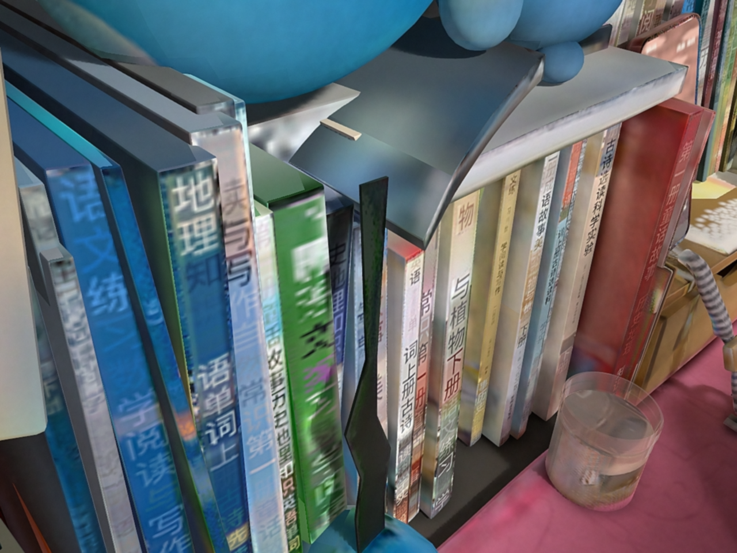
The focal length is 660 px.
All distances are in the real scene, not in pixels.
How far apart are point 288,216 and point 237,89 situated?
38 mm

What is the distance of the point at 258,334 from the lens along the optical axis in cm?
17.7

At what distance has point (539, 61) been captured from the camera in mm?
274

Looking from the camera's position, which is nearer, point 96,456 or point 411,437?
point 96,456

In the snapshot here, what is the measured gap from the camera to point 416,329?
288mm

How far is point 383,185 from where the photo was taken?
0.669 ft

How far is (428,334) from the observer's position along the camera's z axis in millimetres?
316

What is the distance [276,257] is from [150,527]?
0.276 ft

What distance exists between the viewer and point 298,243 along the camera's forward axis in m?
0.200

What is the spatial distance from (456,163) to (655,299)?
9.32 inches

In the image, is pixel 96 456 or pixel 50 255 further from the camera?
pixel 96 456

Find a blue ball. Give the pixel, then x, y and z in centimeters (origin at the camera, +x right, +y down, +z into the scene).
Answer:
[354,530], at (-0.6, 10.5, 27.1)

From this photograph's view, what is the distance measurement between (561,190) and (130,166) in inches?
9.96

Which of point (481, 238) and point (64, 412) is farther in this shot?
point (481, 238)

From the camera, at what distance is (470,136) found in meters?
0.227

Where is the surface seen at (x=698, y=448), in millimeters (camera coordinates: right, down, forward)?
(218, 113, 434)

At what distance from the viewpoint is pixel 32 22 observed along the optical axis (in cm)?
21.0

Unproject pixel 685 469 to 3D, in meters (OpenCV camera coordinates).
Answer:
(0.202, 0.123, 0.419)
